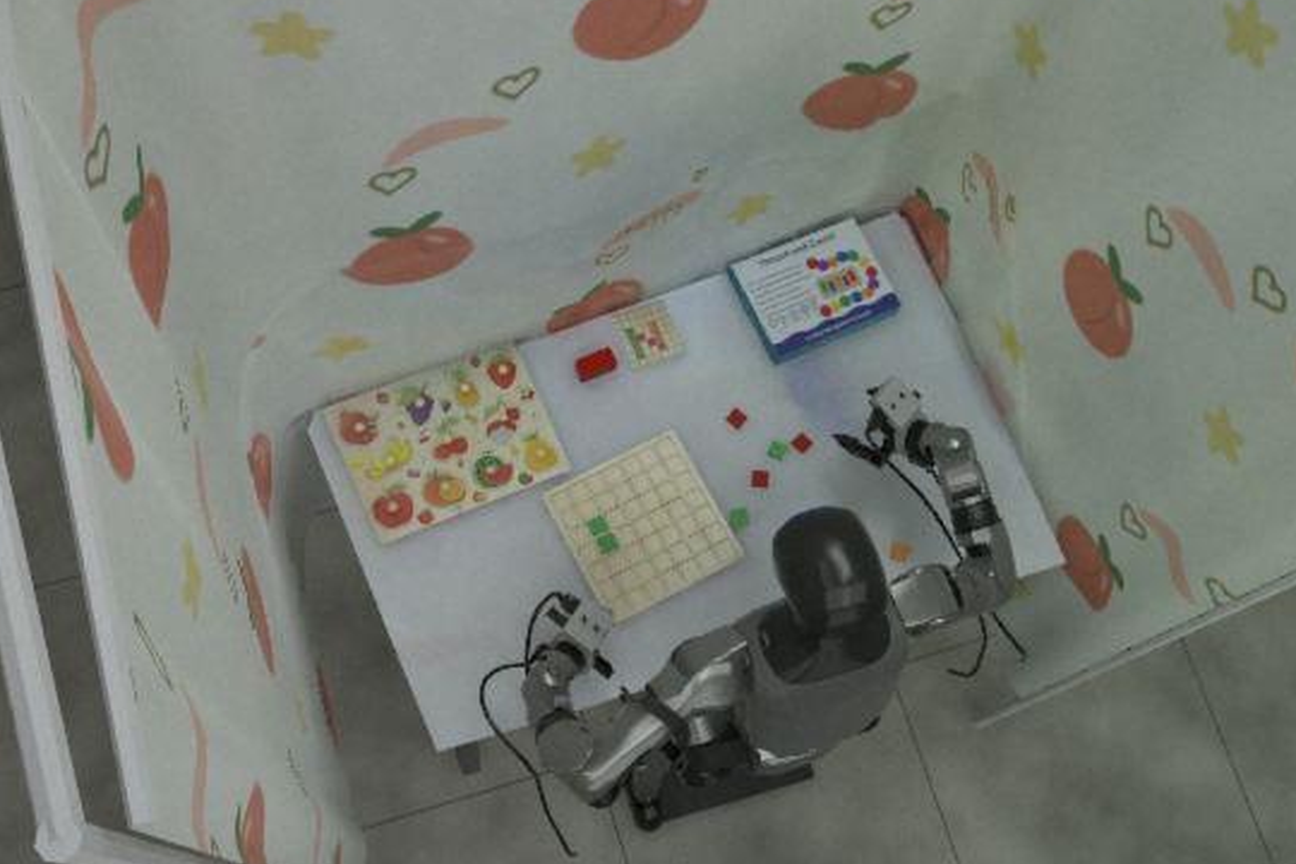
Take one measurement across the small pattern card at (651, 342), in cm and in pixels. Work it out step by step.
Physical size ~ 9.3 cm
Endpoints: (636, 307), (660, 362)
Size in pixels = sqrt((660 - 636)**2 + (362 - 307)**2) = 60 px
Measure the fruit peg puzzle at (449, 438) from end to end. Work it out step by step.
Physical size ~ 28.9 cm
Endpoints: (352, 477), (541, 402)
Size in pixels = sqrt((541 - 352)**2 + (477 - 402)**2) = 203 px
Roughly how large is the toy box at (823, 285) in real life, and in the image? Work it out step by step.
Physical size ~ 21.7 cm
Endpoints: (749, 317), (878, 262)
Size in pixels = sqrt((878 - 749)**2 + (317 - 262)**2) = 140 px
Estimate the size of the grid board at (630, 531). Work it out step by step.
Physical size ~ 21.6 cm
Endpoints: (576, 560), (707, 491)
Size in pixels = sqrt((707 - 576)**2 + (560 - 491)**2) = 148 px
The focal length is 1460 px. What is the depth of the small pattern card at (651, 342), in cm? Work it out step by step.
Distance = focal length * physical size / size in pixels = 1460 * 9.3 / 60 = 226.3 cm
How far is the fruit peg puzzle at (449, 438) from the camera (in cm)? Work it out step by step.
Distance = focal length * physical size / size in pixels = 1460 * 28.9 / 203 = 207.9 cm
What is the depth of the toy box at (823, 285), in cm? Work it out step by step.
Distance = focal length * physical size / size in pixels = 1460 * 21.7 / 140 = 226.3 cm
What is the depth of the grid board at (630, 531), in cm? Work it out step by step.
Distance = focal length * physical size / size in pixels = 1460 * 21.6 / 148 = 213.1 cm
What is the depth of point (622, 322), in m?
2.165
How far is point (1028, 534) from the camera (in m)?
2.158
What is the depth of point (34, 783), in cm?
75.5
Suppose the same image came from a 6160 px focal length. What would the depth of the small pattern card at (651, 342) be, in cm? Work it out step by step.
Distance = focal length * physical size / size in pixels = 6160 * 9.3 / 60 = 954.8 cm
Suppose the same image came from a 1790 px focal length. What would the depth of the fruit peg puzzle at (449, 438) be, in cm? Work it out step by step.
Distance = focal length * physical size / size in pixels = 1790 * 28.9 / 203 = 254.8 cm
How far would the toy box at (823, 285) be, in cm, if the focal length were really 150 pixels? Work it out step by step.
Distance = focal length * physical size / size in pixels = 150 * 21.7 / 140 = 23.2 cm
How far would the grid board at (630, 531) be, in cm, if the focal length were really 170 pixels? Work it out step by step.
Distance = focal length * physical size / size in pixels = 170 * 21.6 / 148 = 24.8 cm
